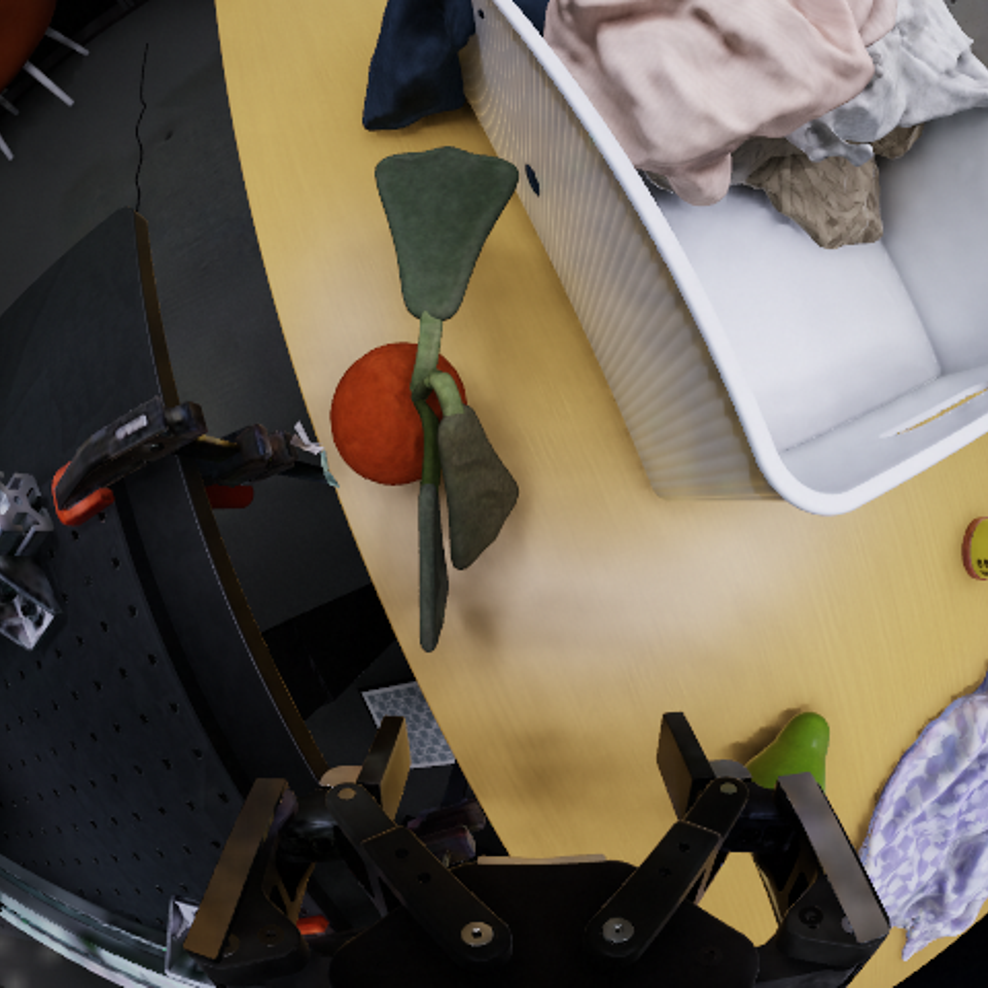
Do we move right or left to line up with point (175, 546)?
left
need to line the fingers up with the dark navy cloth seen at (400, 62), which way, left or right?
left
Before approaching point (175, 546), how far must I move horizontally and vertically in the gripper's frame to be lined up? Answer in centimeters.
17 cm to the left / 5 cm up
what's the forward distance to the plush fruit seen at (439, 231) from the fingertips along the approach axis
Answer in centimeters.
~5 cm
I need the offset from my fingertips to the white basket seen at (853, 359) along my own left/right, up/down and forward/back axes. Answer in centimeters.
23 cm to the right / 15 cm up / 15 cm forward
